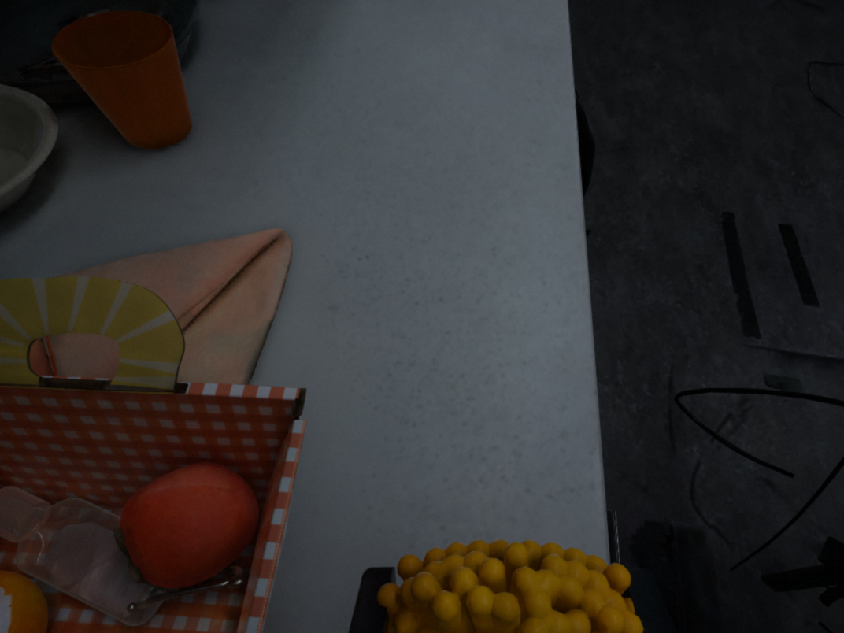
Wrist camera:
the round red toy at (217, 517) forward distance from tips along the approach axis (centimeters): 7.9
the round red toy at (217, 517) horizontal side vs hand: left
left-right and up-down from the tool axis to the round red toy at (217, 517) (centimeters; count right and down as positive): -11.1, 5.0
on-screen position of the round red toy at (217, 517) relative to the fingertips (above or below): above
